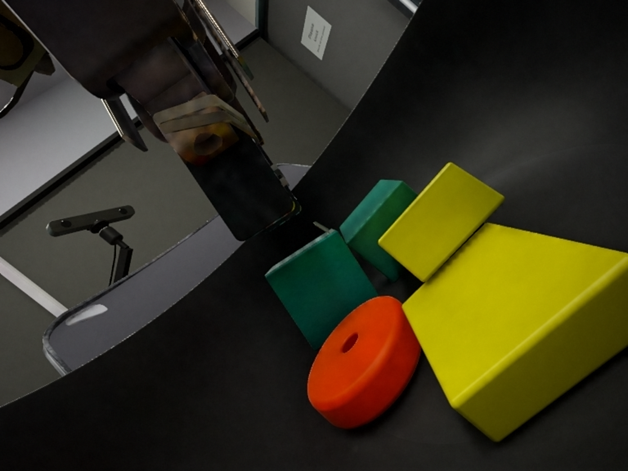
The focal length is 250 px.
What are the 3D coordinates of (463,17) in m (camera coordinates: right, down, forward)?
(0.054, -0.079, 0.093)

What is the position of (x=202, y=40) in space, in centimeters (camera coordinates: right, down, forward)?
(-3.7, -6.4, 8.4)

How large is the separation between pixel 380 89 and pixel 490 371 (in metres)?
0.13

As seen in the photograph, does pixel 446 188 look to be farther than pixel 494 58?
No

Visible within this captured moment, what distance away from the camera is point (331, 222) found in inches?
5.96

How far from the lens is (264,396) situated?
84 millimetres

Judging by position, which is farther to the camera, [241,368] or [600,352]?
[241,368]

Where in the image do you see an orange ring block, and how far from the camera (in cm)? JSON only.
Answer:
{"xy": [349, 396], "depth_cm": 5.5}

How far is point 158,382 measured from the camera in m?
0.07

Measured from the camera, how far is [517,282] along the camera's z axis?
4.0 centimetres

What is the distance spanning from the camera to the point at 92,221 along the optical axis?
61.4 cm

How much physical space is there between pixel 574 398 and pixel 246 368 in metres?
0.09

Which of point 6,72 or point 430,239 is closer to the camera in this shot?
point 430,239

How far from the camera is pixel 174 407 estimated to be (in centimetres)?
7.0

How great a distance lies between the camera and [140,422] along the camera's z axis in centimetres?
6.1

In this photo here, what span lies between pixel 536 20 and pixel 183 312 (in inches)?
6.20

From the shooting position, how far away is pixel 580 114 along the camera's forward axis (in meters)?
0.07

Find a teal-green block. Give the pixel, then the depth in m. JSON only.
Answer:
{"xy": [311, 277], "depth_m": 0.091}

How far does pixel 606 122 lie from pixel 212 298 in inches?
5.60

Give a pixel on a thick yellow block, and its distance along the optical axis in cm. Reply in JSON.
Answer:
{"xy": [437, 232], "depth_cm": 6.1}
